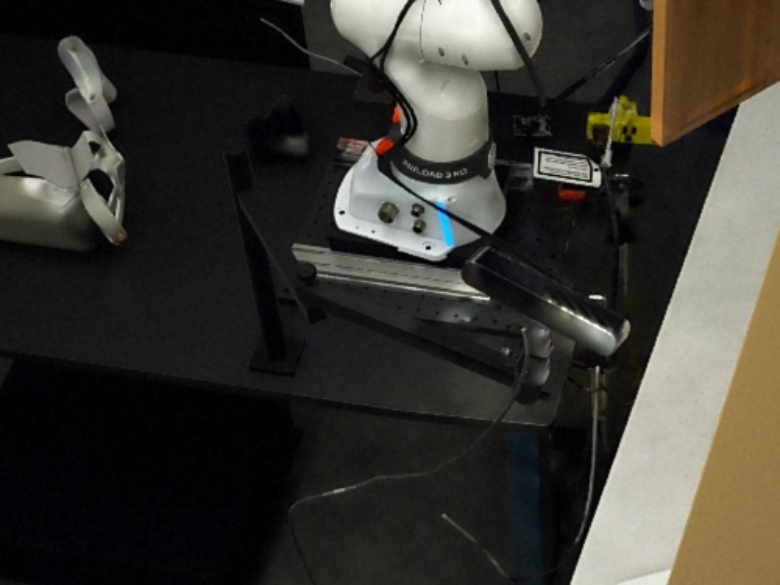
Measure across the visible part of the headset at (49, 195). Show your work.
Actual span: about 14.0 cm
Opposite edges: (47, 145), (52, 247)
Span in pixels = sqrt((52 - 47)^2 + (247 - 145)^2) = 102 px
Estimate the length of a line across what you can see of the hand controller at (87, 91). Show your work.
Actual span: about 13.5 cm
Opposite edges: (59, 46), (111, 129)
Span in pixels = sqrt((111 - 59)^2 + (129 - 46)^2) = 98 px
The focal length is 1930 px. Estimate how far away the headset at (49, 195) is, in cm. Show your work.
Depth = focal length * actual span / span in pixels = 1930 * 14.0 / 102 = 264.9 cm
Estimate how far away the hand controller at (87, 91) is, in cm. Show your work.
Depth = focal length * actual span / span in pixels = 1930 * 13.5 / 98 = 265.9 cm
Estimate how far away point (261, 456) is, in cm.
317.1
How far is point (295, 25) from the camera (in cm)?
312.3
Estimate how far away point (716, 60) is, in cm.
193.5
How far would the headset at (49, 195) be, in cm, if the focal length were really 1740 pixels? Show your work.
Depth = focal length * actual span / span in pixels = 1740 * 14.0 / 102 = 238.8 cm
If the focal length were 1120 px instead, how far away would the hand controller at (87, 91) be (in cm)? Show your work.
Depth = focal length * actual span / span in pixels = 1120 * 13.5 / 98 = 154.3 cm
